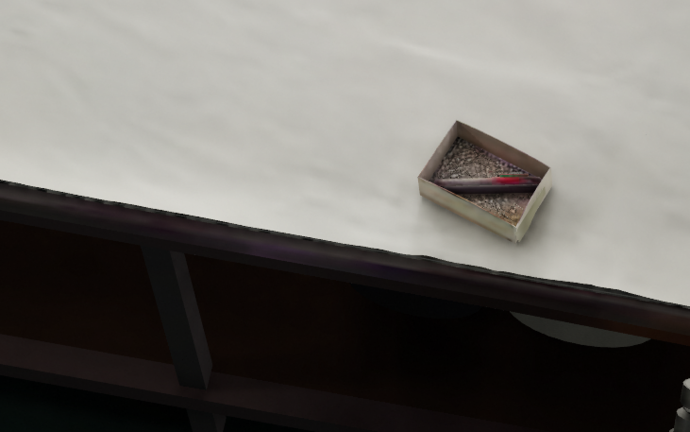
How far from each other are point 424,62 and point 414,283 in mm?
306

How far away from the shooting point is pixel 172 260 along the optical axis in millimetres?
4716

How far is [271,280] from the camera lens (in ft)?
17.015

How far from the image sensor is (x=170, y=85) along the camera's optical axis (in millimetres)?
4592

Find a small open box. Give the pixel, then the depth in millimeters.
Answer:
(495, 144), 4488 millimeters

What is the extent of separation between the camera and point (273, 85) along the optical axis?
180.39 inches

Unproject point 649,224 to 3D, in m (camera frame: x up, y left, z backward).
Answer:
(-0.011, -0.382, -4.464)

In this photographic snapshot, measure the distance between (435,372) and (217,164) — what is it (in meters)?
0.701

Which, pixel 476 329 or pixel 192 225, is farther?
pixel 476 329

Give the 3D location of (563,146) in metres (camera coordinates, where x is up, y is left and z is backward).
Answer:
(0.087, -0.276, -4.517)

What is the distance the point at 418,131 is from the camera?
14.896ft

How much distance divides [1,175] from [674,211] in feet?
2.805

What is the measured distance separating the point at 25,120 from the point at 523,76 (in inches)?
25.35

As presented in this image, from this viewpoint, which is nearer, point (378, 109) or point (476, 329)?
point (378, 109)

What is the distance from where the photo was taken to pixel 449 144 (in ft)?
14.801

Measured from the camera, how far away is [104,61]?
4613mm

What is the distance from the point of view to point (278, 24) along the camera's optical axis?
4.621 metres
